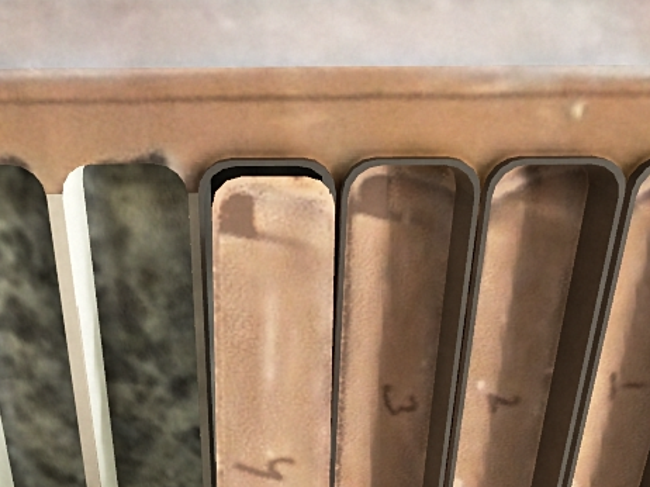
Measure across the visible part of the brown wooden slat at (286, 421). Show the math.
True span ≈ 2.1 cm
Endpoints: (215, 421), (330, 421)
Apparent span = 330 - 215 = 115 px
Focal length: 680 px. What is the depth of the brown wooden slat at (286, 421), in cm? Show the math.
Distance from the camera = focal length * true span / apparent span = 680 * 2.1 / 115 = 12.4 cm
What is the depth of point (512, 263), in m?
0.130
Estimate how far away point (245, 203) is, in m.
0.114
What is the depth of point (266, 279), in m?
0.117
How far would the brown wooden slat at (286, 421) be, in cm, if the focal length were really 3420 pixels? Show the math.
Distance from the camera = focal length * true span / apparent span = 3420 * 2.1 / 115 = 62.5 cm
